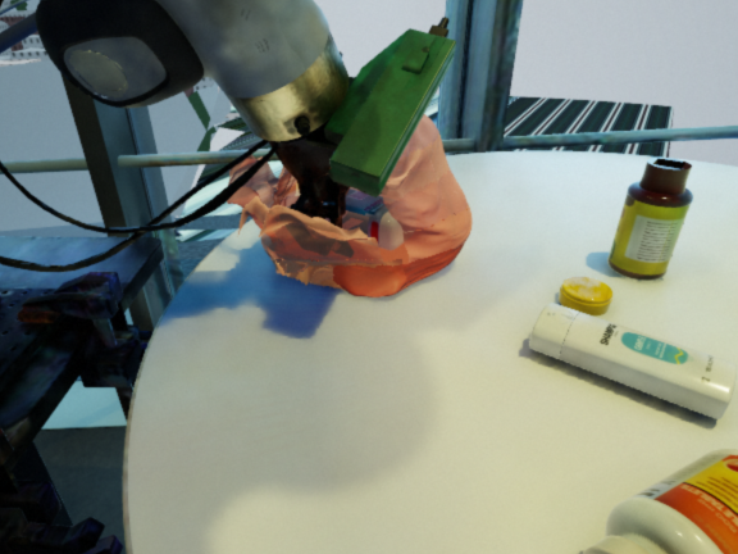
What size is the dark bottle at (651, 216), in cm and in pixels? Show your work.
Real size ≈ 11.0 cm
Edge pixels: (629, 278), (673, 159)
Size in the image = √((673 - 629)² + (278 - 159)²) = 127 px
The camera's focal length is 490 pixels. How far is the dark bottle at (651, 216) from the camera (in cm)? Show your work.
Depth = focal length × real size / size in the image = 490 × 11.0 / 127 = 42.4 cm
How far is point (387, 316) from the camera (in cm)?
42.3
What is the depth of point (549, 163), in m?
0.75
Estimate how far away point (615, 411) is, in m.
0.32
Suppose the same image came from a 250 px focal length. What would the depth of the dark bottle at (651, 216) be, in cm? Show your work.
Depth = focal length × real size / size in the image = 250 × 11.0 / 127 = 21.7 cm
